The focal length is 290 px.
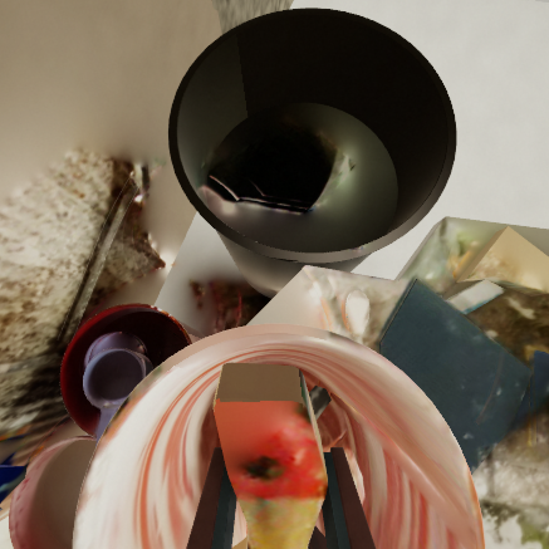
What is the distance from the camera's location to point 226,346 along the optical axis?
21.0 centimetres

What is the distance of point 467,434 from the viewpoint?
32.4cm

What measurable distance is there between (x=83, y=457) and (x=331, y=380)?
755 millimetres

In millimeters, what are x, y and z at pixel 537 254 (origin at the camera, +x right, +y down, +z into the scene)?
(316, -23, 357)

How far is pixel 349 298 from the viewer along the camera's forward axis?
1.174 feet

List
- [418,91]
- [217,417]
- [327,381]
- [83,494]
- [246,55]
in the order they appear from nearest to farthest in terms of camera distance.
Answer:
[217,417], [83,494], [327,381], [418,91], [246,55]

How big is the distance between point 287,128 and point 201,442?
712 mm

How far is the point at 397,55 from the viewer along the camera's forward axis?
579 millimetres

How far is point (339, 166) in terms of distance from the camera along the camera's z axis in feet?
2.39

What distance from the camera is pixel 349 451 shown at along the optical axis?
31.4 centimetres

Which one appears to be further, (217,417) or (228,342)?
(228,342)

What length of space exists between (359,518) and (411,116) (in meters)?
0.72

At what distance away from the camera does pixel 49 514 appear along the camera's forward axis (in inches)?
26.59

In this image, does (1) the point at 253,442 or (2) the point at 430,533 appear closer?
(1) the point at 253,442

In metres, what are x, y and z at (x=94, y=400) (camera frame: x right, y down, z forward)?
(-0.394, 0.277, 0.626)

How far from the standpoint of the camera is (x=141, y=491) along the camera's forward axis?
222mm

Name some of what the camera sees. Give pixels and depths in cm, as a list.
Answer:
- large black container [269,142]: 74.6 cm
- wooden block [494,261]: 35.5 cm
- small white strip [457,300]: 35.5 cm

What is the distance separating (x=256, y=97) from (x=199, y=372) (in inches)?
27.53
